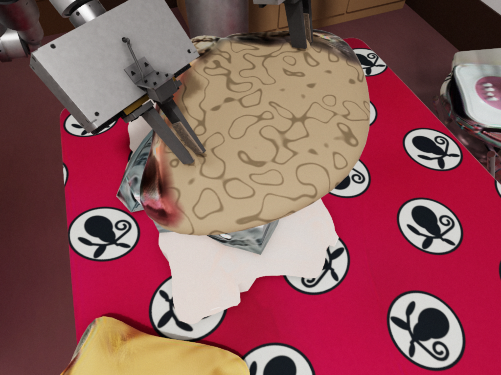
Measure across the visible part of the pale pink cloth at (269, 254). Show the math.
Actual size ≈ 28.7 cm
Opposite edges: (171, 279), (338, 238)
Size in pixels = sqrt((338 - 171)^2 + (279 - 238)^2) = 172 px
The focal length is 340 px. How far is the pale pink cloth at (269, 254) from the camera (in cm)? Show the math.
Depth = focal length * actual size / size in pixels = 340 * 28.7 / 172 = 56.7 cm
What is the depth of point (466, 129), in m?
0.90
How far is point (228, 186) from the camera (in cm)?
42.5
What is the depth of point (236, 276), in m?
0.56
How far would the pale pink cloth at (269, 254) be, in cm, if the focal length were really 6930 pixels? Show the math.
Depth = focal length * actual size / size in pixels = 6930 * 28.7 / 172 = 1156.3 cm
